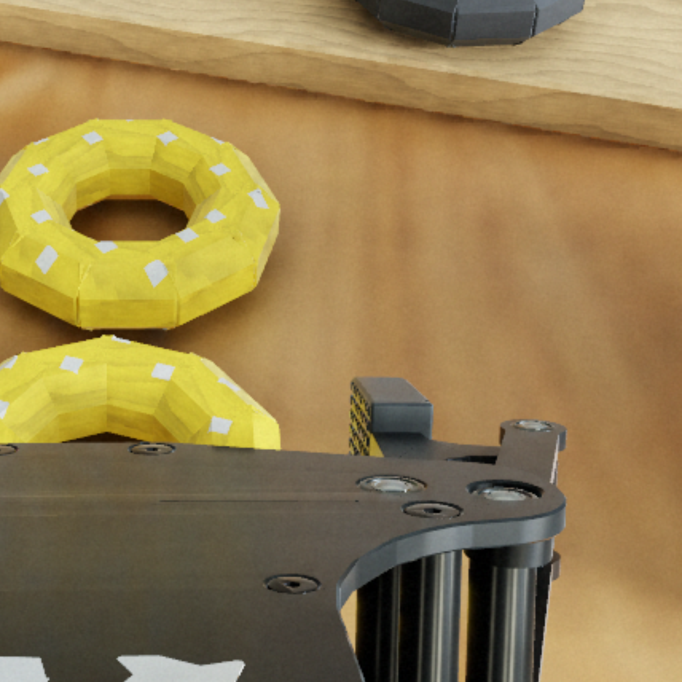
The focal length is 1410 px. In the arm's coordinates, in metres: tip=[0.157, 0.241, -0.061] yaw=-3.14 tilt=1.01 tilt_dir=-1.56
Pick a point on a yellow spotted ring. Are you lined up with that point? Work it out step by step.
Yellow spotted ring: at (196, 185)
Where the gripper would land if it went straight down: (101, 571)
Error right in the image ≈ 0.015 m
Error up in the image ≈ 0.081 m
Image right, in the arm's axes = (cos(yaw), sin(yaw)) = (cos(-3.14), sin(-3.14)) = (-1.000, -0.002)
Image up, in the arm's axes = (-sin(yaw), cos(yaw)) = (0.002, -1.000)
Move = error right × image right + error up × image up = 0.015 × (-1.000, -0.002) + 0.081 × (0.002, -1.000) = (-0.015, -0.081) m
New position = tip + move = (0.157, 0.241) + (-0.015, -0.081) = (0.142, 0.160) m
Distance to move = √((-0.015)² + (-0.081)²) = 0.082 m
Lined up (within 0.02 m)? 0.082 ≥ 0.02, so no
